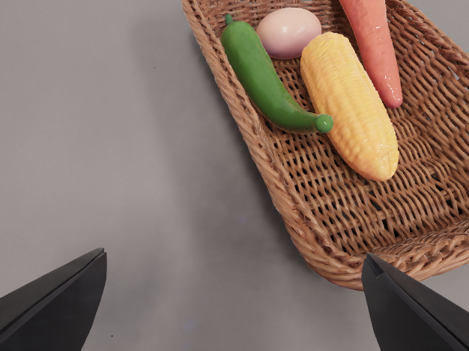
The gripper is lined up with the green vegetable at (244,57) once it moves 0.3 cm to the right and 4.6 cm up.
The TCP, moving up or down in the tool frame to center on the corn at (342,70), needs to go 3.9 cm up.
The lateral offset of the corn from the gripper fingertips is 7.3 cm to the right.
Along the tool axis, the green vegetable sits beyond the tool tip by 23.0 cm.
